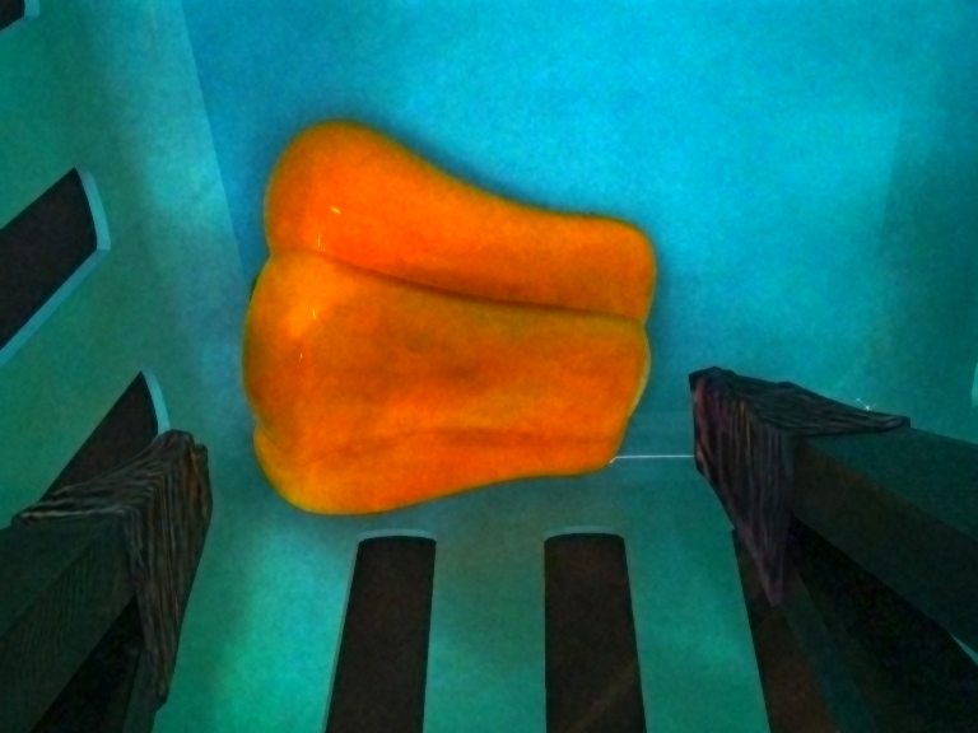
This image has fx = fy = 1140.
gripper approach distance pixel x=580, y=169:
3.1 cm
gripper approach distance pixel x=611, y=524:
1.9 cm
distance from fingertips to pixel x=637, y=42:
5.7 cm
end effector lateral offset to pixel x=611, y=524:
2.7 cm right
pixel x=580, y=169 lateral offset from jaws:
2.1 cm right
